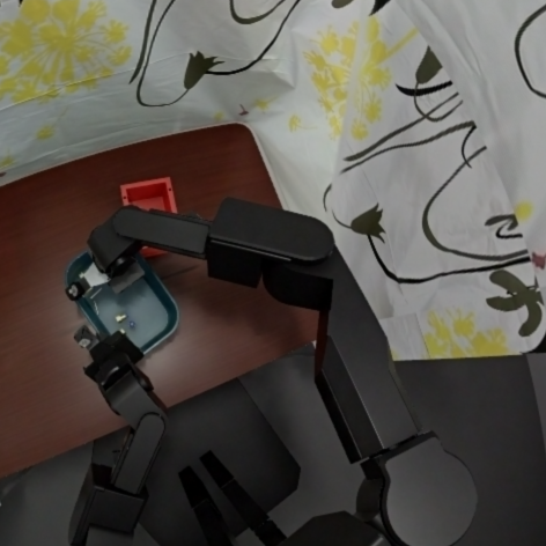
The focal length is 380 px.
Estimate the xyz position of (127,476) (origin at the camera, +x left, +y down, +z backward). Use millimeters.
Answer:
(238, 321, -519)

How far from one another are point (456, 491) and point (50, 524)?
158.1cm

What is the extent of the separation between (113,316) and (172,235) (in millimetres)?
334

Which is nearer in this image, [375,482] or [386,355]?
[375,482]

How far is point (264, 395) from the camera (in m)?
1.573

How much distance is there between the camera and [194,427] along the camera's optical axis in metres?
1.213

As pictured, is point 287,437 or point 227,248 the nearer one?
point 227,248

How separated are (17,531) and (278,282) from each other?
158.0cm

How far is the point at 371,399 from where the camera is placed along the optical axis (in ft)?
1.328

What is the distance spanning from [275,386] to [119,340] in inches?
43.09

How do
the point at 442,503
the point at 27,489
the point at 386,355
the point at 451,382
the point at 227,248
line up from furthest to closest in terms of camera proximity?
1. the point at 451,382
2. the point at 27,489
3. the point at 227,248
4. the point at 386,355
5. the point at 442,503

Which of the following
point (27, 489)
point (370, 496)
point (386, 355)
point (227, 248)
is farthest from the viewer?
point (27, 489)

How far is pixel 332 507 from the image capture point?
1.550 metres

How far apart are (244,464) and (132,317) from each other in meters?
0.780

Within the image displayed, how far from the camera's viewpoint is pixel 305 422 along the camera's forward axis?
63.26 inches

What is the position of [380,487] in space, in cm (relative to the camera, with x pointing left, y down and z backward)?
(-11.6, 22.8, -35.0)

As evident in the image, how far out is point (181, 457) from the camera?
1.170m

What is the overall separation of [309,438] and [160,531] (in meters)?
0.787

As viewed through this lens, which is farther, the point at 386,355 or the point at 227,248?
the point at 227,248

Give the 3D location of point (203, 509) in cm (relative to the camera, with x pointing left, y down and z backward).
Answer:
(17.8, 58.3, -80.5)

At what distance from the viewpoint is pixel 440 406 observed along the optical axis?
188.7cm

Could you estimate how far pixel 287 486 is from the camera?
1.268 metres

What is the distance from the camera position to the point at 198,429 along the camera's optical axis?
3.986 ft
